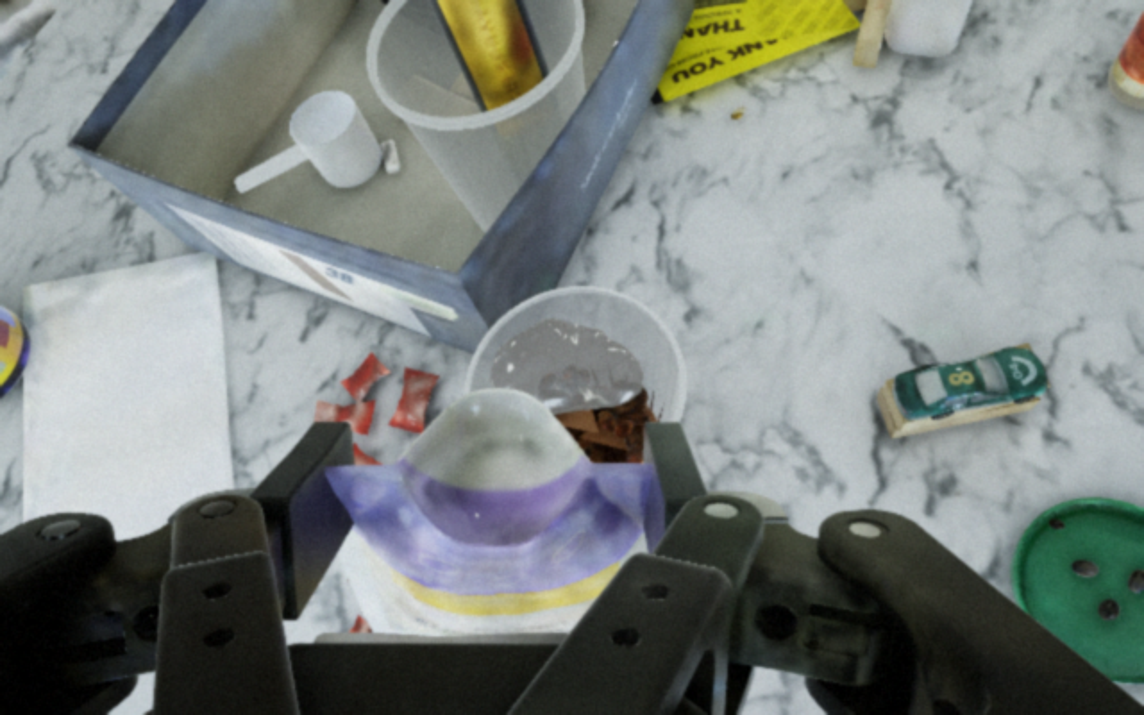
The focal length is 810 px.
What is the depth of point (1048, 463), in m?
0.418
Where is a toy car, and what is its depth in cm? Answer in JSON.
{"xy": [946, 386], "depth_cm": 39.4}
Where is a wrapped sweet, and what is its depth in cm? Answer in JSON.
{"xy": [361, 381], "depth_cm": 49.9}
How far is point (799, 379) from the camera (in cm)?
45.9
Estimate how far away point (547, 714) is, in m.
0.069
